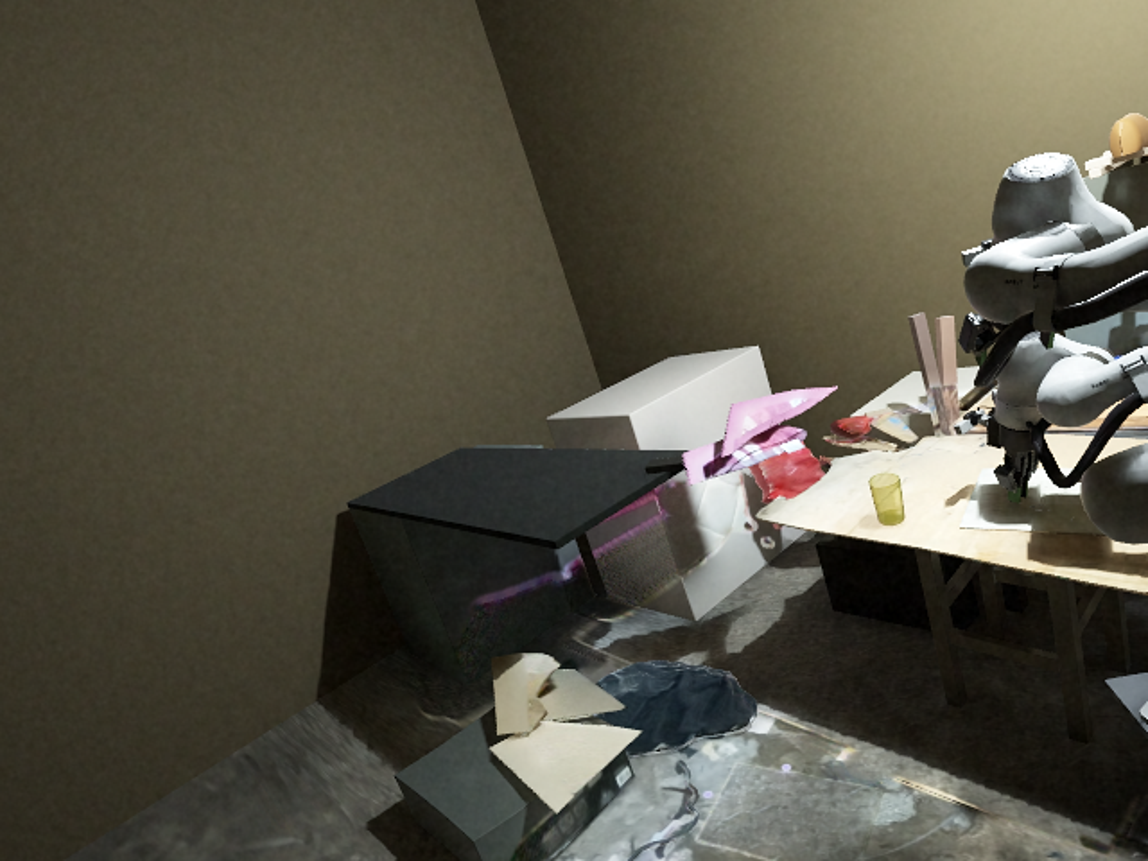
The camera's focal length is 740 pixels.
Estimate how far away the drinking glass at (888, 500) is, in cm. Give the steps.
Physical span: about 11.1 cm
Edges: (882, 473), (895, 525)
Apparent span = sqrt((895 - 882)^2 + (525 - 473)^2) = 54 px
Distance from the camera = focal length * physical span / apparent span = 740 * 11.1 / 54 = 152.1 cm
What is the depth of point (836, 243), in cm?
238.6
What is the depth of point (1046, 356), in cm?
127.8
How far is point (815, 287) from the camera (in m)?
2.51
